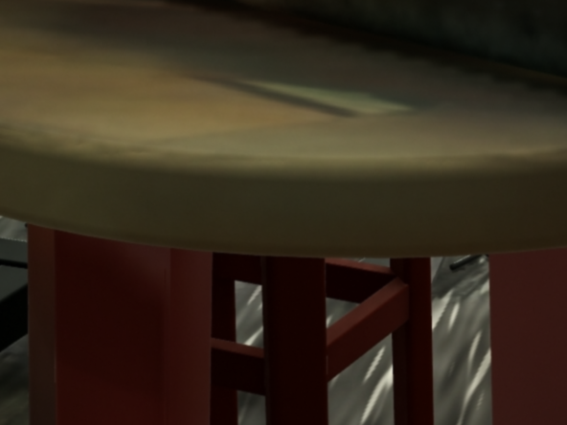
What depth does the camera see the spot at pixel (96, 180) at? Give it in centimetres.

approximately 45.3 centimetres

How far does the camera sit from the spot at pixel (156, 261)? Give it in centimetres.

approximately 48.6 centimetres

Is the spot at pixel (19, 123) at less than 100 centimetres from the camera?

yes

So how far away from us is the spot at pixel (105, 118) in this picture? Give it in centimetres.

approximately 47.4 centimetres

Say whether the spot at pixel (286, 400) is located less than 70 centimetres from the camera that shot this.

no

